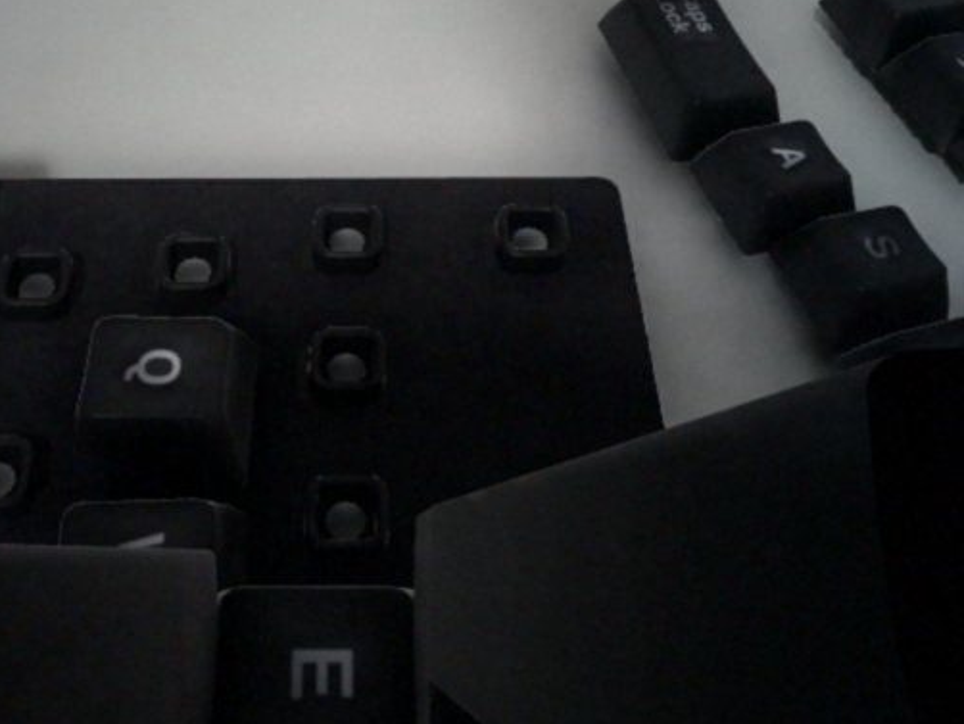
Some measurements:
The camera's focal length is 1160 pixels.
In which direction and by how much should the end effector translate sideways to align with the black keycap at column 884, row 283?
right: 7.1cm
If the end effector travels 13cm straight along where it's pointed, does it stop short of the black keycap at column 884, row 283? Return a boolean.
false
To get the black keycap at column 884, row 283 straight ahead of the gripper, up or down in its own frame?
up
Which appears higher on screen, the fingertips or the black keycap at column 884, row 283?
the black keycap at column 884, row 283
